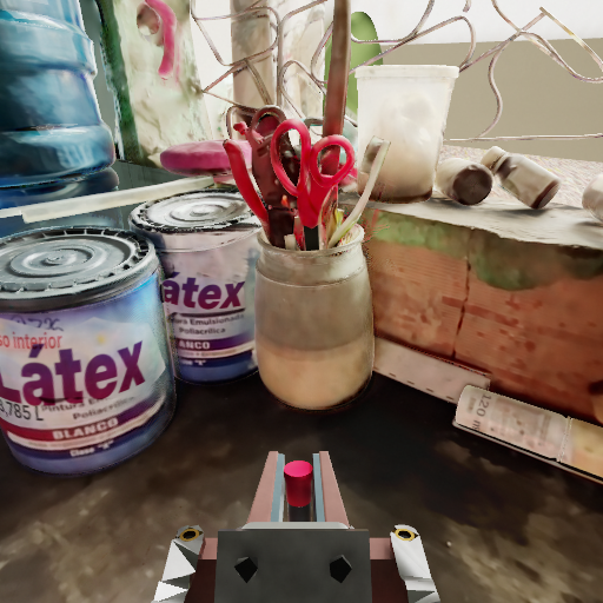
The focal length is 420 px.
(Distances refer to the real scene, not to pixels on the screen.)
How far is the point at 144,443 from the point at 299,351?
0.186 m

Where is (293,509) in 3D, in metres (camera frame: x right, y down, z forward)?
(-0.004, 0.096, 0.195)

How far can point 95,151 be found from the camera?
50.9cm

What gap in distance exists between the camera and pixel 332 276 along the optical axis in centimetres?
40.1

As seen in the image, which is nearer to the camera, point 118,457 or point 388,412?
point 118,457

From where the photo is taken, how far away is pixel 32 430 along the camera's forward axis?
1.252ft

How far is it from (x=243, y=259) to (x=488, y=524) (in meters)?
0.341

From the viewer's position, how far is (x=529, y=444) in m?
0.408

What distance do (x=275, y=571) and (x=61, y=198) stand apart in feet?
1.717

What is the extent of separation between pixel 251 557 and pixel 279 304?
34.4 centimetres

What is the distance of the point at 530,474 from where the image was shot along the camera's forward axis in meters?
0.400

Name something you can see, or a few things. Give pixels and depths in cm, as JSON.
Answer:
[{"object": "paint tub", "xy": [116, 357], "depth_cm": 37.8}, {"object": "beige jar", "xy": [316, 371], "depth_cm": 44.2}, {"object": "red scissors", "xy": [310, 199], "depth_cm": 36.8}, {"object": "white tube", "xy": [551, 428], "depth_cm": 39.9}]

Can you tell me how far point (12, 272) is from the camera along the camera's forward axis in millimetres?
365

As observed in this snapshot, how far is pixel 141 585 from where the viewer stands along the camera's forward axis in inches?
12.57

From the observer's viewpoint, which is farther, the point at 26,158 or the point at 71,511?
the point at 26,158

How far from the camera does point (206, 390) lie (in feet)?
1.725

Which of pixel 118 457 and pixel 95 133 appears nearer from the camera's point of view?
pixel 118 457

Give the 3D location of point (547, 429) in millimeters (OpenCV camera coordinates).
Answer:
(231, 120, 400)
